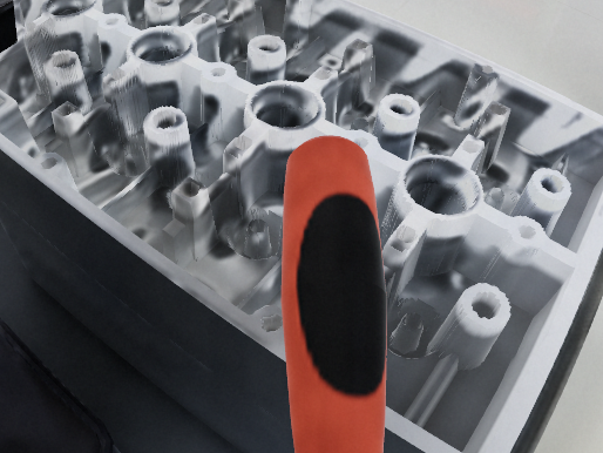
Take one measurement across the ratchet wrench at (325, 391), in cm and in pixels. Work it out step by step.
Real span: about 1.2 cm
Opposite edges: (288, 391), (385, 391)
Span in the image = 385 - 288 = 97 px
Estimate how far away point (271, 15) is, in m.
0.41
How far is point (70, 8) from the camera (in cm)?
38.6
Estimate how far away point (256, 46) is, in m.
0.34
